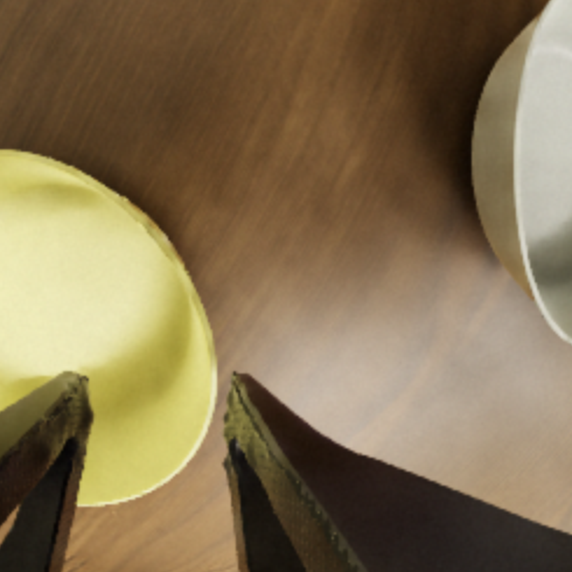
measured depth of pixel (498, 141) = 10.6 centimetres
viewer distance to pixel (267, 330) = 15.4 centimetres
pixel (552, 229) observed depth = 15.1 centimetres
